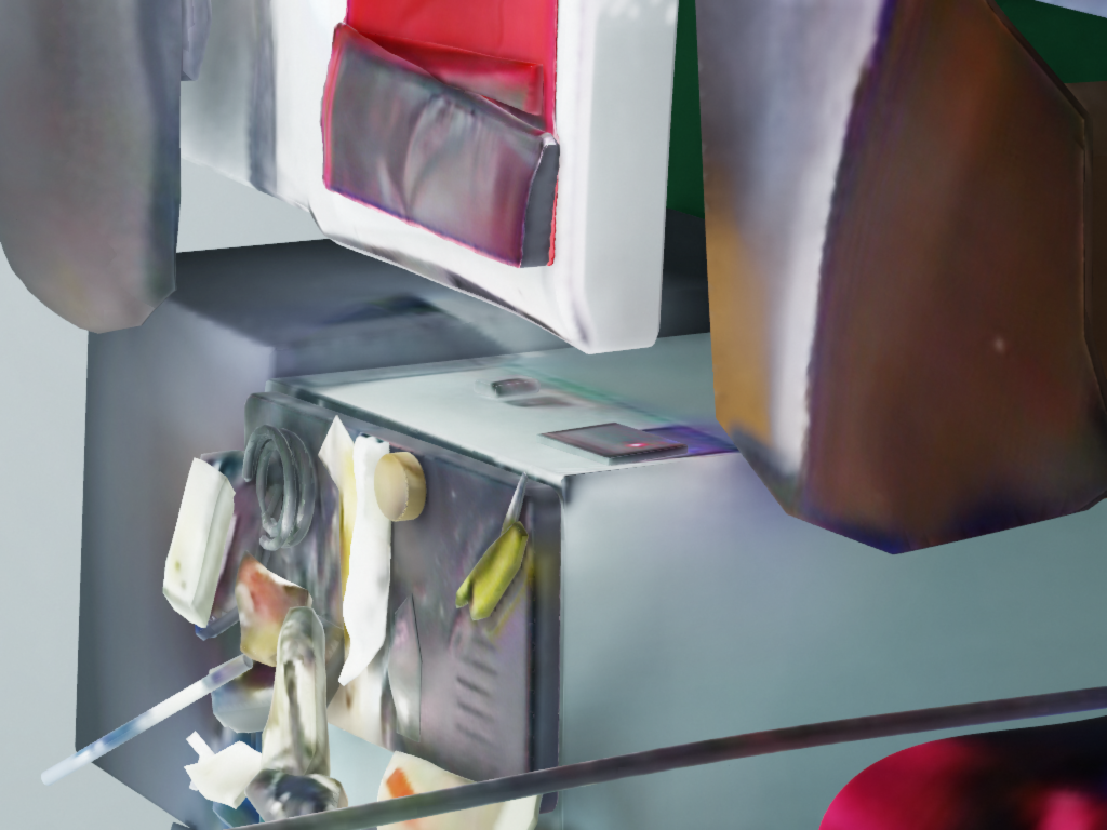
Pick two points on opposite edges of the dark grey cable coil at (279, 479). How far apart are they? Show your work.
True size ≈ 11.3 cm
Opposite edges: (265, 424), (296, 544)
Size in the image = √((296 − 265)² + (544 − 424)²) = 124 px
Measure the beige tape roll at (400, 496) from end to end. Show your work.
True size ≈ 6.0 cm
Opposite edges: (399, 451), (399, 520)
Size in the image = 520 − 451 = 69 px
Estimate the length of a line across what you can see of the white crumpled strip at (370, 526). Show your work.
True size ≈ 21.3 cm
Opposite edges: (361, 672), (376, 437)
Size in the image = √((376 − 361)² + (672 − 437)²) = 235 px
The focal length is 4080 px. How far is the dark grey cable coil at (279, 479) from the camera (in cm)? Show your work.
Depth = focal length × true size / size in the image = 4080 × 11.3 / 124 = 371.8 cm
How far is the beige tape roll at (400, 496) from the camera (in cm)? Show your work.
Depth = focal length × true size / size in the image = 4080 × 6.0 / 69 = 354.8 cm
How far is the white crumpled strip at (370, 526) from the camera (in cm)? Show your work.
Depth = focal length × true size / size in the image = 4080 × 21.3 / 235 = 369.8 cm
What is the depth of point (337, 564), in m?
3.695
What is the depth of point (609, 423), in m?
3.593
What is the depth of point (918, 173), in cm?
326.1
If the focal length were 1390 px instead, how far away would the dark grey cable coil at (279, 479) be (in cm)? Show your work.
Depth = focal length × true size / size in the image = 1390 × 11.3 / 124 = 126.7 cm
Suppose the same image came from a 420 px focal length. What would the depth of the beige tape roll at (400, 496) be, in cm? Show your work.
Depth = focal length × true size / size in the image = 420 × 6.0 / 69 = 36.5 cm
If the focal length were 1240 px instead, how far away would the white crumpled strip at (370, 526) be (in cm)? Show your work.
Depth = focal length × true size / size in the image = 1240 × 21.3 / 235 = 112.4 cm
